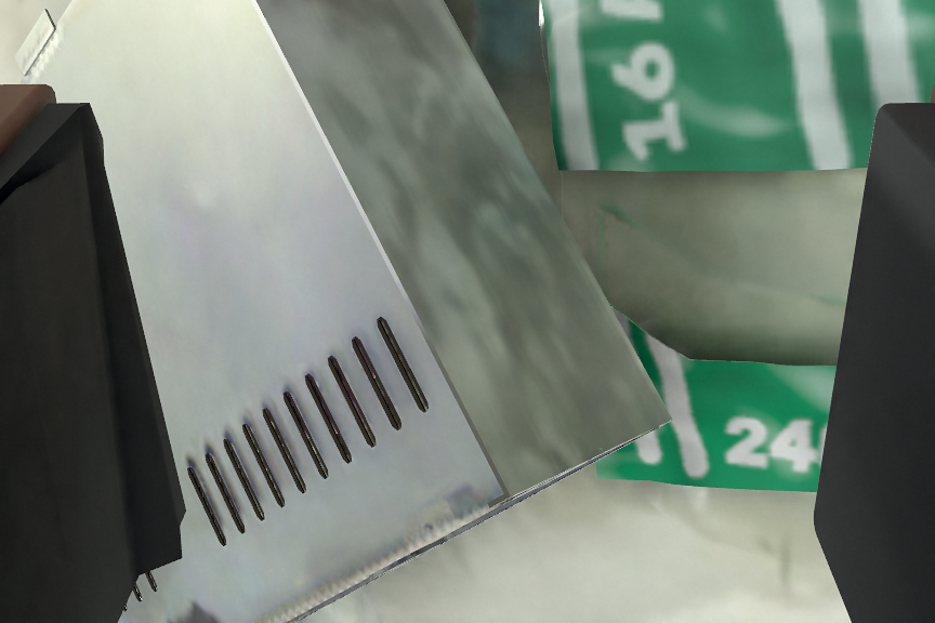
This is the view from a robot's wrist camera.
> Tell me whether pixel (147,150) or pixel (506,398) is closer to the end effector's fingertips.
pixel (506,398)
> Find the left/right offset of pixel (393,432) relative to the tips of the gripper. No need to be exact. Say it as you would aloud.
left one centimetre
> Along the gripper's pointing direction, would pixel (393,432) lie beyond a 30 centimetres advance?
no
